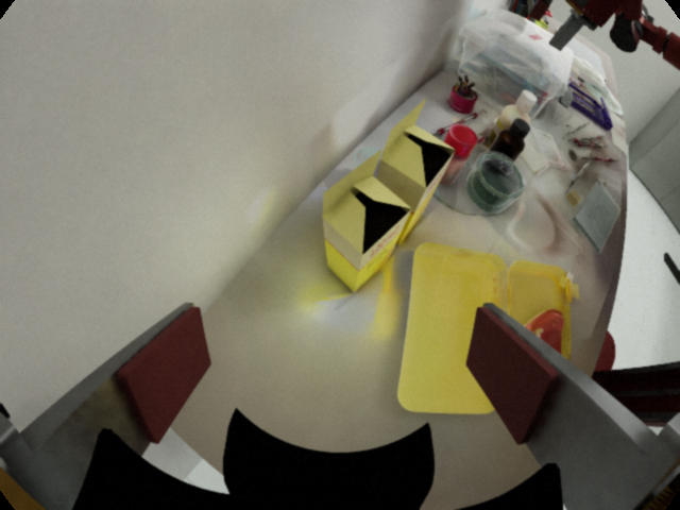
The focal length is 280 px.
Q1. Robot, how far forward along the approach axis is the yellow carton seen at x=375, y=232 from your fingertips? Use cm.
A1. 12.4 cm

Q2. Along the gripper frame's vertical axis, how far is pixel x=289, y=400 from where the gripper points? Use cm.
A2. down: 15.1 cm

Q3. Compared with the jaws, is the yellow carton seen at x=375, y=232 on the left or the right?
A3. right

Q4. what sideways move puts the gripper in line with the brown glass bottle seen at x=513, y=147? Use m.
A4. right: 0.224 m

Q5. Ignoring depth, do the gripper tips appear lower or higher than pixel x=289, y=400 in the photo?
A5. higher

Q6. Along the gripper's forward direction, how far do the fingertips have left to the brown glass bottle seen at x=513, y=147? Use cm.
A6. 24.4 cm

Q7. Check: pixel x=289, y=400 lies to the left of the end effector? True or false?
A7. true

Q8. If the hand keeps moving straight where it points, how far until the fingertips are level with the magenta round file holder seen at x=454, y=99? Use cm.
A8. 35.0 cm

